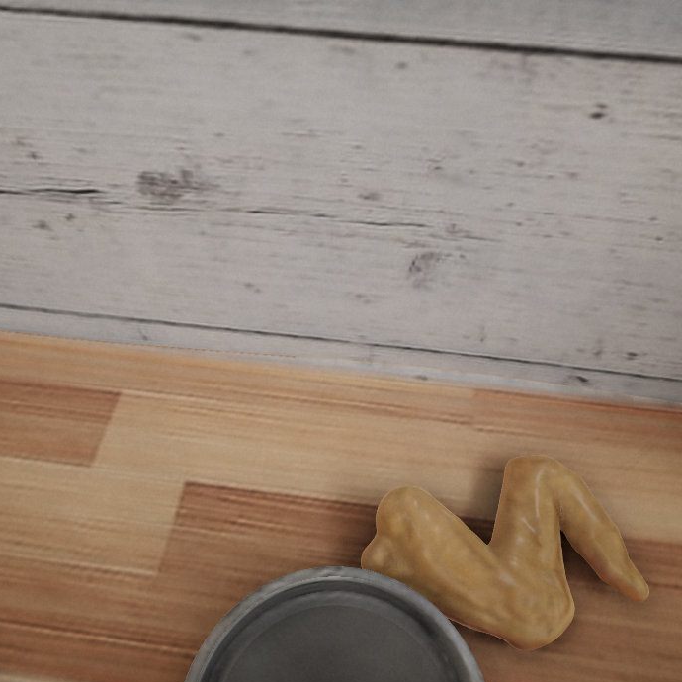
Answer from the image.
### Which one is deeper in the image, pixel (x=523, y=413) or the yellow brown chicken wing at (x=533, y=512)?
Pixel (x=523, y=413)

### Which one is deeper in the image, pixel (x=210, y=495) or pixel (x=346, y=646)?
Pixel (x=210, y=495)

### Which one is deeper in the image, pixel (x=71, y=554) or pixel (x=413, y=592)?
Pixel (x=71, y=554)

